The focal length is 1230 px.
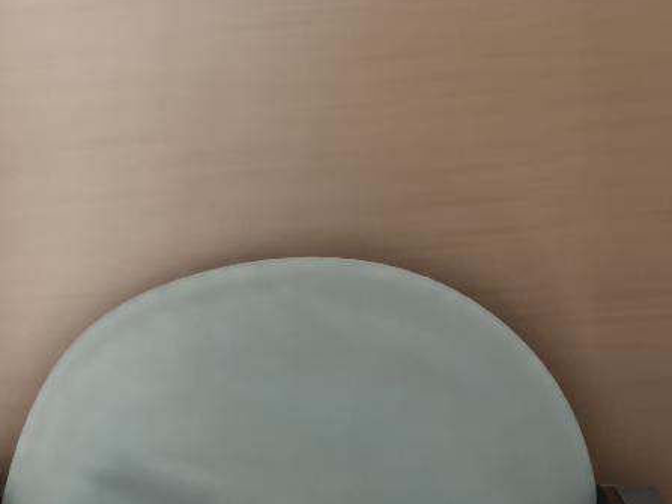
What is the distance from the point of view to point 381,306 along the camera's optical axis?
0.14 m

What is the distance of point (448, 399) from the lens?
0.480 feet

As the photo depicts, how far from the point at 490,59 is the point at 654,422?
5.1cm

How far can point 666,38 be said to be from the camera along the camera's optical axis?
0.487 ft

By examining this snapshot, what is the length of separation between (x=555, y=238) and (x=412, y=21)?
32 mm

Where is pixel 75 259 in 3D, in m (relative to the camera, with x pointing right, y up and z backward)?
(-0.032, -0.001, -0.152)

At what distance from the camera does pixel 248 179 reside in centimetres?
15.1

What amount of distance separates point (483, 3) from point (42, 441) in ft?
0.24

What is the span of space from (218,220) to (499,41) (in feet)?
0.13

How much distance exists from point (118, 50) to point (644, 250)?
6.9 cm

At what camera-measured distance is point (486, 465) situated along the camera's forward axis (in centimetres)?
14.8

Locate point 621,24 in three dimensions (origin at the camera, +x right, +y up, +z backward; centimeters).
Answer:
(3.4, 2.7, -14.8)

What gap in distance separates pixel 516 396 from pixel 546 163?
2.9 centimetres

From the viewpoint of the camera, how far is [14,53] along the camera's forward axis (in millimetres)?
147

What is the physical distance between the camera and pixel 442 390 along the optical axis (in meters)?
0.15

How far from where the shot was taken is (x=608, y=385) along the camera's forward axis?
15.7 centimetres

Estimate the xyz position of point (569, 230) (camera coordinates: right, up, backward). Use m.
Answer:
(0.029, 0.003, -0.153)

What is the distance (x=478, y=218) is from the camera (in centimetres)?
15.2
